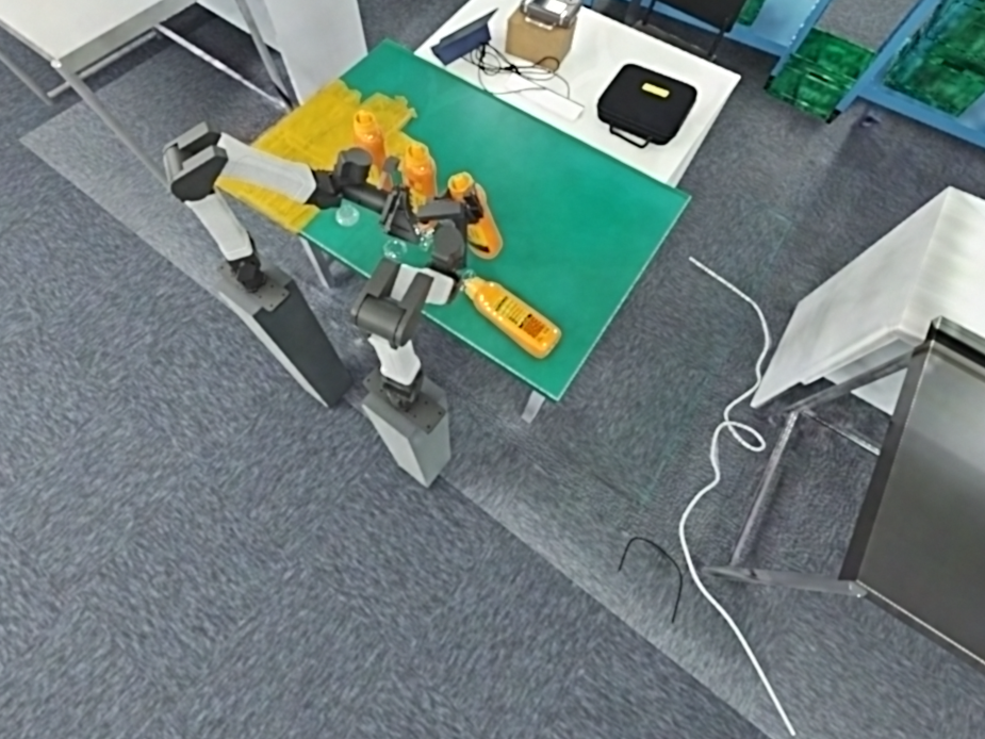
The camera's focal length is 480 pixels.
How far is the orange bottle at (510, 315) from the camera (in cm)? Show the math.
Actual size ≈ 27.2 cm
Endpoints: (469, 284), (553, 347)
Size in the image = √((553 − 469)² + (347 − 284)²) = 105 px
Distance from the camera = focal length × actual size ÷ size in the image = 480 × 27.2 ÷ 105 = 124.3 cm
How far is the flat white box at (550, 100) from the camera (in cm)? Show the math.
Actual size ≈ 27.9 cm
Endpoints: (508, 79), (579, 114)
Size in the image = √((579 − 508)² + (114 − 79)²) = 79 px
Distance from the camera = focal length × actual size ÷ size in the image = 480 × 27.9 ÷ 79 = 169.5 cm
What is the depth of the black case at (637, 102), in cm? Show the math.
Actual size ≈ 27.5 cm
Endpoints: (606, 86), (683, 125)
Size in the image = √((683 − 606)² + (125 − 86)²) = 86 px
Distance from the camera = focal length × actual size ÷ size in the image = 480 × 27.5 ÷ 86 = 153.5 cm
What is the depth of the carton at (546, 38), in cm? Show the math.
Actual size ≈ 24.4 cm
Endpoints: (505, 30), (572, 43)
Size in the image = √((572 − 505)² + (43 − 30)²) = 68 px
Distance from the camera = focal length × actual size ÷ size in the image = 480 × 24.4 ÷ 68 = 172.2 cm
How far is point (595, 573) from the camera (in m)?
1.71
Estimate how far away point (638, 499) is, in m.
1.82
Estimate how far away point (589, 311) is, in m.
1.30
